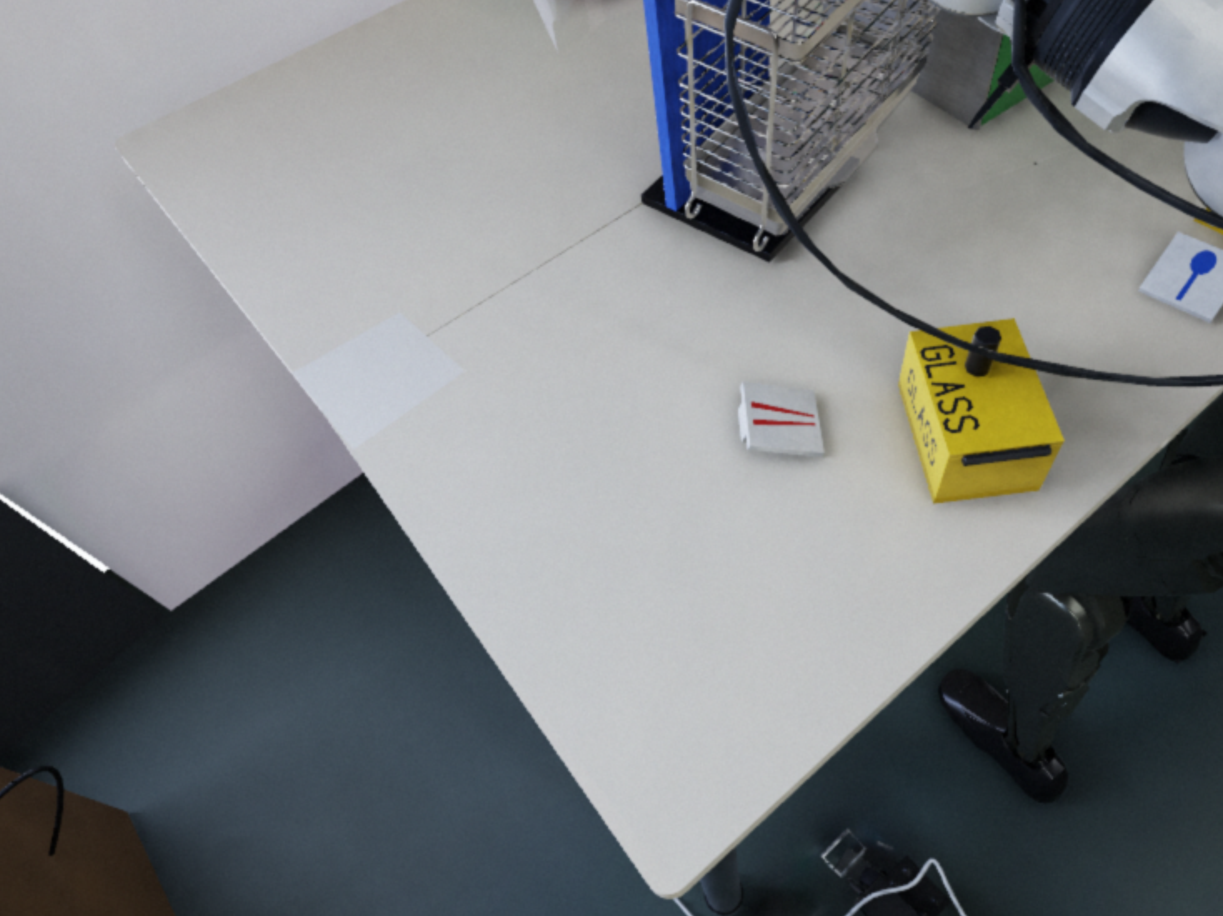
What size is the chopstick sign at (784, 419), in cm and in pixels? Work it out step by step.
Actual size ≈ 5.2 cm
Endpoints: (738, 414), (819, 423)
Size in pixels = sqrt((819 - 738)^2 + (423 - 414)^2) = 81 px
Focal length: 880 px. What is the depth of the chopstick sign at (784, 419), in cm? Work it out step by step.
Depth = focal length * actual size / size in pixels = 880 * 5.2 / 81 = 56.5 cm
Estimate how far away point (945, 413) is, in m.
0.50
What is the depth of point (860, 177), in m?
0.68
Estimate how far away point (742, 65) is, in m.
0.57
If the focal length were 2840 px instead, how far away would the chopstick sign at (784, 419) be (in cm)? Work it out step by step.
Depth = focal length * actual size / size in pixels = 2840 * 5.2 / 81 = 182.3 cm
